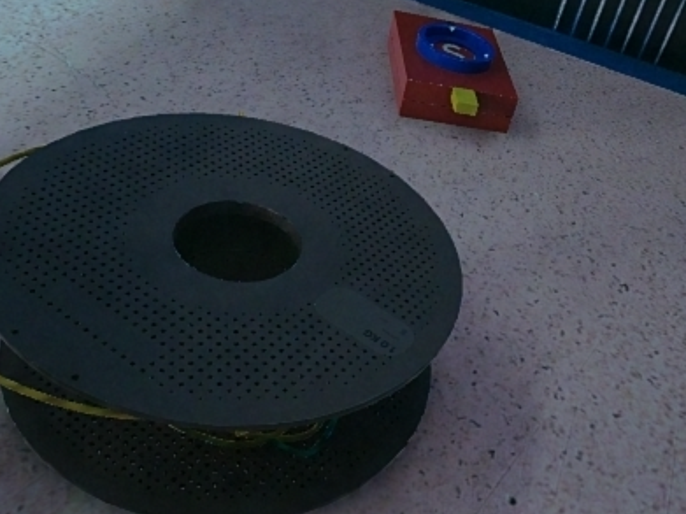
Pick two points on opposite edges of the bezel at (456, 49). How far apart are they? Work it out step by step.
True size ≈ 6.0 cm
Edges: (417, 36), (492, 61)
Apparent size = sqrt((492 - 417)^2 + (61 - 36)^2) = 79 px
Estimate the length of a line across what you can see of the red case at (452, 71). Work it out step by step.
True size ≈ 10.0 cm
Edges: (389, 62), (512, 81)
Apparent size = sqrt((512 - 389)^2 + (81 - 62)^2) = 124 px
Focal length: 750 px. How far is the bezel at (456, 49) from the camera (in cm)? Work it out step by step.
Distance from the camera = focal length * true size / apparent size = 750 * 6.0 / 79 = 57.0 cm
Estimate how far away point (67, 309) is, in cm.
27.5
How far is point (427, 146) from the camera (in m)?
0.54
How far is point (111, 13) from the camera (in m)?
0.56
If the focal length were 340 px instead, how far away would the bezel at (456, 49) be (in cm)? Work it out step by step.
Distance from the camera = focal length * true size / apparent size = 340 * 6.0 / 79 = 25.8 cm
